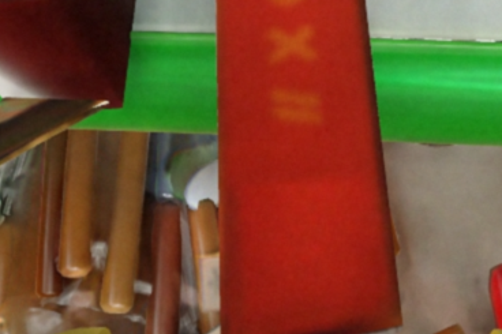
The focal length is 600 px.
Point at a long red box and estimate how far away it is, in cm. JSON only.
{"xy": [337, 258], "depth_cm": 9.9}
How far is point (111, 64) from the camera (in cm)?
15.5
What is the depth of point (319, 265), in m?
0.098
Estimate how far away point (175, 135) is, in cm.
49.7
